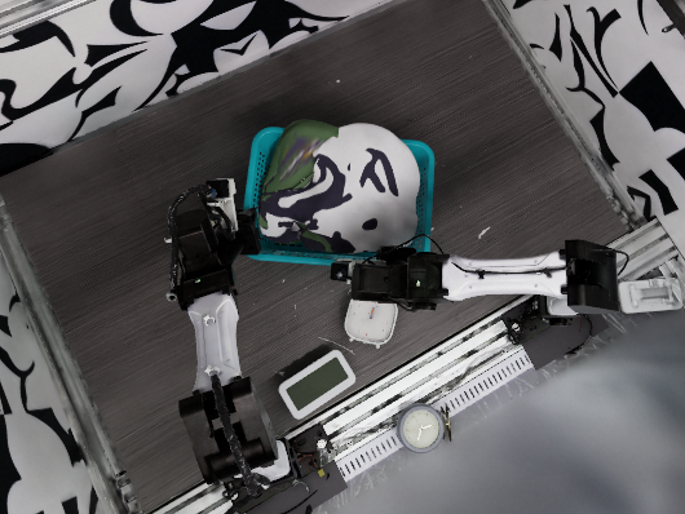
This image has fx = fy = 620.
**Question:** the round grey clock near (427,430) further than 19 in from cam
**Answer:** Yep.

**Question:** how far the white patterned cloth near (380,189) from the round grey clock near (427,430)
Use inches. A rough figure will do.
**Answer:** Approximately 18 in.

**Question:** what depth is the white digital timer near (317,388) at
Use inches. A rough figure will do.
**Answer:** Approximately 46 in.

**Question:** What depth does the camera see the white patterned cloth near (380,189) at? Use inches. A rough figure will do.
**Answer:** Approximately 46 in.

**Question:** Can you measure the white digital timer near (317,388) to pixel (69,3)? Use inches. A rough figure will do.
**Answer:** Approximately 30 in.

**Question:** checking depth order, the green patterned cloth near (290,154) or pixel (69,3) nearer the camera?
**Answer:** Pixel (69,3).

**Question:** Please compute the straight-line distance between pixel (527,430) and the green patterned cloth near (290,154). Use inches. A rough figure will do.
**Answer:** Approximately 28 in.

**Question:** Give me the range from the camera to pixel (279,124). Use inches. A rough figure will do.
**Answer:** Approximately 52 in.

